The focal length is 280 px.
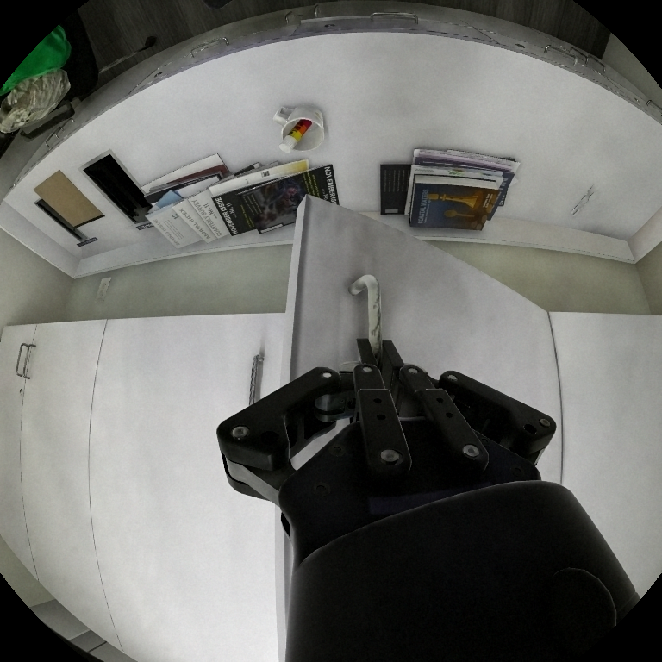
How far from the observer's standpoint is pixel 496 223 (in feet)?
2.620

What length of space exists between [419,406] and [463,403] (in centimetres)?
3.6

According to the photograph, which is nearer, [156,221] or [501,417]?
[501,417]

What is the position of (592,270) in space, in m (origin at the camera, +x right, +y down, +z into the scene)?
(0.984, -0.229, 0.721)

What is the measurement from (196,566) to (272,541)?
168 millimetres

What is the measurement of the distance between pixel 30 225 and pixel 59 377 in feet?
3.053

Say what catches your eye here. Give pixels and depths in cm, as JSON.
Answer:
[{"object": "door", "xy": [63, 440], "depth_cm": 42.0}, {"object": "thick book", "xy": [452, 203], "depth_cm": 68.3}, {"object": "pale grey magazine", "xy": [202, 202], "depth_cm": 69.3}]

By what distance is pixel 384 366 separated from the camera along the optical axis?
0.499 feet

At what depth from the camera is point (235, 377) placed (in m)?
0.423

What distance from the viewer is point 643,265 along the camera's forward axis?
64.4 centimetres

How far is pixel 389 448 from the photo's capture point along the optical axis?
0.072 metres

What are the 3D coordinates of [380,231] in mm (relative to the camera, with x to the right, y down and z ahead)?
(42, -85, 228)

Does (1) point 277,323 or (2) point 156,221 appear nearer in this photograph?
(1) point 277,323

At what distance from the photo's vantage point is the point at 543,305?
712 millimetres

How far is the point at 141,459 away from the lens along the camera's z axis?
39.4 cm

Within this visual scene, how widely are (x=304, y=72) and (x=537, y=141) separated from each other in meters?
0.606

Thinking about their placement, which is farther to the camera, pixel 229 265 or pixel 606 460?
pixel 229 265

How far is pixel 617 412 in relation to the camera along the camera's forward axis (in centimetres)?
30.7
